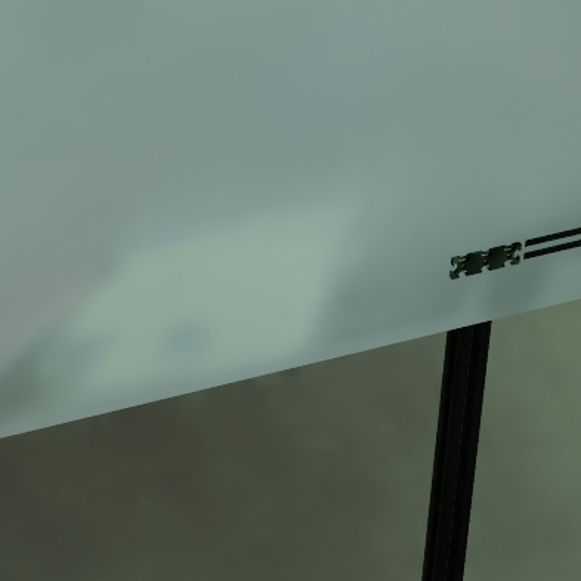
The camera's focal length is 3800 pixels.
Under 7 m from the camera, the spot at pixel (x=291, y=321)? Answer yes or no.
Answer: yes
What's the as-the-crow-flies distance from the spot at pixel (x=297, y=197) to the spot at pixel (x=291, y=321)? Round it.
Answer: 0.2 m
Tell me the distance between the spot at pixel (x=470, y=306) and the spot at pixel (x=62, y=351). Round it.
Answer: 0.5 m
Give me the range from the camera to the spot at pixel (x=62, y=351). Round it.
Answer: 4.3 m
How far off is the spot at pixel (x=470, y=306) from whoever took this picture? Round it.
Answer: 4.6 m
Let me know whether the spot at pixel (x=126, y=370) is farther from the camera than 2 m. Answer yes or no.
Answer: yes
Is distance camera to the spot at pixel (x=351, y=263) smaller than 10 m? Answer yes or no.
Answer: yes
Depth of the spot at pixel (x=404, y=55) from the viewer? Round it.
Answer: 4.3 m
